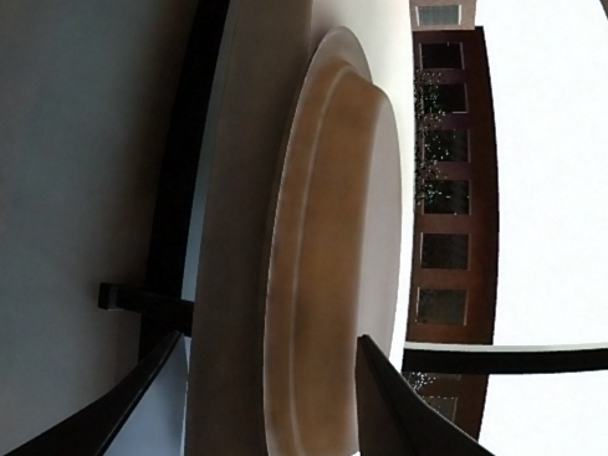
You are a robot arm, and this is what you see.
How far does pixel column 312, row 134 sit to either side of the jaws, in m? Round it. 0.01 meters right
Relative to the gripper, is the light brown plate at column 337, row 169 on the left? No
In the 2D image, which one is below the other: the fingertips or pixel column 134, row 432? Pixel column 134, row 432
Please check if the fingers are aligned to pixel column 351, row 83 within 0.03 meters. No
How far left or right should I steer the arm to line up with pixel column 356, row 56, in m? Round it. 0.04 meters right
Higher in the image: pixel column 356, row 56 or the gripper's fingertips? Pixel column 356, row 56
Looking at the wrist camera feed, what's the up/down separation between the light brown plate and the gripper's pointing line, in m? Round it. 0.04 meters up
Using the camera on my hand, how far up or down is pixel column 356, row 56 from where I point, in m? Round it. 0.10 meters up
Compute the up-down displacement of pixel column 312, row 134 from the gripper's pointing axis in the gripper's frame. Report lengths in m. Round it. 0.05 meters up
